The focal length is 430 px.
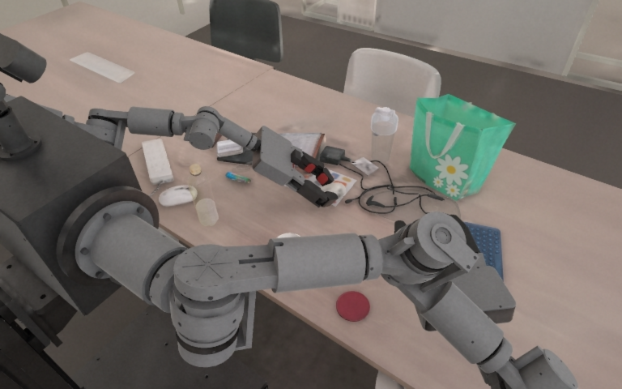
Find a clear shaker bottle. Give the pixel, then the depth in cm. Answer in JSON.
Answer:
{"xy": [378, 142], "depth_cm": 146.2}

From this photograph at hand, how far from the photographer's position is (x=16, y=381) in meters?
0.834

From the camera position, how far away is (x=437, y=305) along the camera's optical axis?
65.2cm

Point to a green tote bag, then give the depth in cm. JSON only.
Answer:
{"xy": [441, 158], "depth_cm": 135.2}

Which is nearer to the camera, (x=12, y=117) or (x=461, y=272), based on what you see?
(x=461, y=272)

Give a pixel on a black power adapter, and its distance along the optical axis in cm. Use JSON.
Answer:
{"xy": [339, 153], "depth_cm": 153.0}

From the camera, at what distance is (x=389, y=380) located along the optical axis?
3.361 feet

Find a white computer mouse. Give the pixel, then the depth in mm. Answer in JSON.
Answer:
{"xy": [168, 198], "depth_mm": 1386}

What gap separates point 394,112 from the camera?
1403 mm

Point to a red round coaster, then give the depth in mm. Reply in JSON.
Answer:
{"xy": [345, 307], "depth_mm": 1109}

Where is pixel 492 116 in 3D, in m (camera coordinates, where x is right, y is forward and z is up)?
(0.562, 1.325, 0.241)

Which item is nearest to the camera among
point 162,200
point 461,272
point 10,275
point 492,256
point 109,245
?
point 461,272

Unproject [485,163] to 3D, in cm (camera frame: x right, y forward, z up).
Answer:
(54.3, 133.5, 9.7)

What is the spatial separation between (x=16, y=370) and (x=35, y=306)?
16.0 cm

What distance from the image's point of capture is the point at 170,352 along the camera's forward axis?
1395 mm

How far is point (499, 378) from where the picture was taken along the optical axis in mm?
689

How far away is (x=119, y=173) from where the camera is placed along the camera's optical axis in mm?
682

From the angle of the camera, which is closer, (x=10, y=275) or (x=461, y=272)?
(x=461, y=272)

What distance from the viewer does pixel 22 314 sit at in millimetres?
731

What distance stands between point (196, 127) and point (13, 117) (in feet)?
1.569

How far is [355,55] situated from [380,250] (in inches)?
57.85

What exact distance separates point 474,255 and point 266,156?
73.7 centimetres
